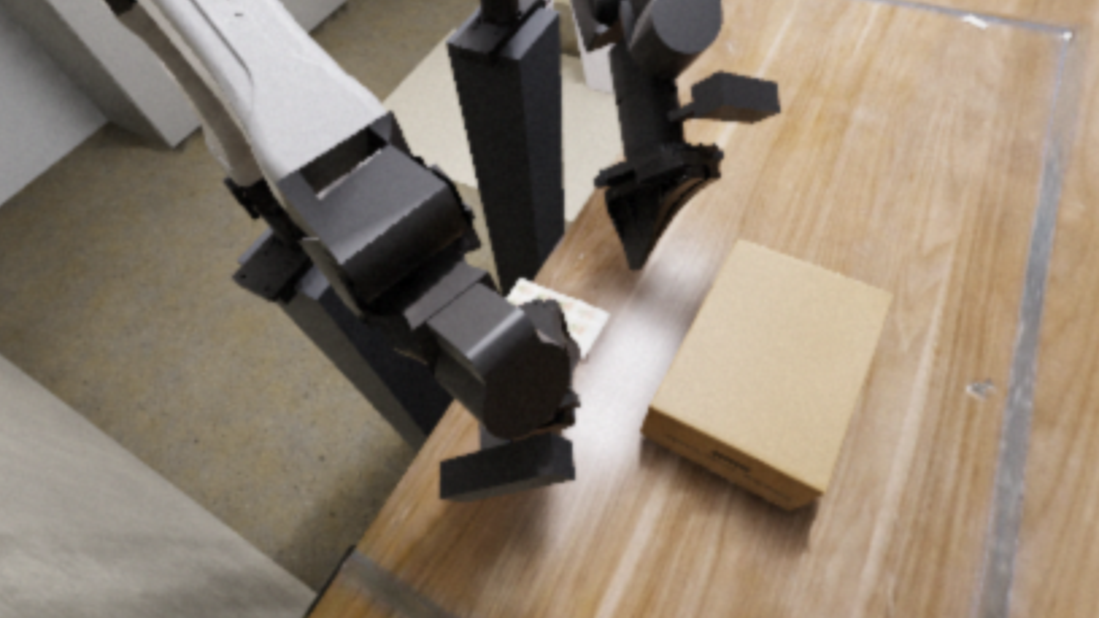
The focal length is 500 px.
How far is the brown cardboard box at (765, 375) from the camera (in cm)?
46.8
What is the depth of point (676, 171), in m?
0.449
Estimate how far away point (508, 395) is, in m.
0.248
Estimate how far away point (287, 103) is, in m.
0.230
